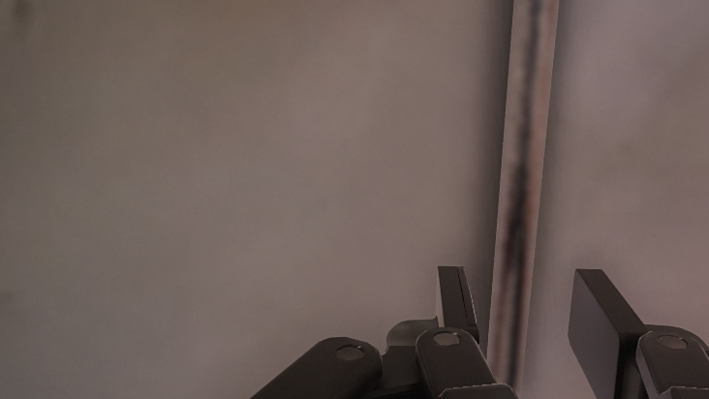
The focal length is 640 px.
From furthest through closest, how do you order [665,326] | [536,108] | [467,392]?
[536,108]
[665,326]
[467,392]

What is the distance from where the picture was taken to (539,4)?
15.6 centimetres

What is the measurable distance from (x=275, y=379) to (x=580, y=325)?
0.274 feet

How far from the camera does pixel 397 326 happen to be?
0.447 feet

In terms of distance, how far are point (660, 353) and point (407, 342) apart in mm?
48

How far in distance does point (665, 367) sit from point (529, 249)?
2.70 inches

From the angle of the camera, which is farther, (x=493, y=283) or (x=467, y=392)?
(x=493, y=283)

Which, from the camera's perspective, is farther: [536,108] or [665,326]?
[536,108]

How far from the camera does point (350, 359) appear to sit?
0.114 m

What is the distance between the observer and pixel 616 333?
128mm

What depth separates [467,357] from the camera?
11.3 centimetres

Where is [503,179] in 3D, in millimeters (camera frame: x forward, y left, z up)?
(173, -41, 5)

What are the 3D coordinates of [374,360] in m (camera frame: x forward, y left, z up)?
(0.114, -0.004, -0.029)

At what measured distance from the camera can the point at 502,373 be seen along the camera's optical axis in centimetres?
18.6

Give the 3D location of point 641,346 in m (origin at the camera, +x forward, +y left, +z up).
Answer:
(0.118, -0.055, -0.028)

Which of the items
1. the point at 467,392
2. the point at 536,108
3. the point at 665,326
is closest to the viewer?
the point at 467,392

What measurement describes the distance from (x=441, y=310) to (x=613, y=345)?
0.037 meters

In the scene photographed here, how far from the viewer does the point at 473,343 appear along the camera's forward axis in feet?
0.389

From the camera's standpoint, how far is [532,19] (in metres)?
0.158

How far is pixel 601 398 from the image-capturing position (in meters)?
0.137

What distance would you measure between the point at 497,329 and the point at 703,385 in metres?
0.083

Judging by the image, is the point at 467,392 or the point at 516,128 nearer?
the point at 467,392

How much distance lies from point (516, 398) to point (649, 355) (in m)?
0.035
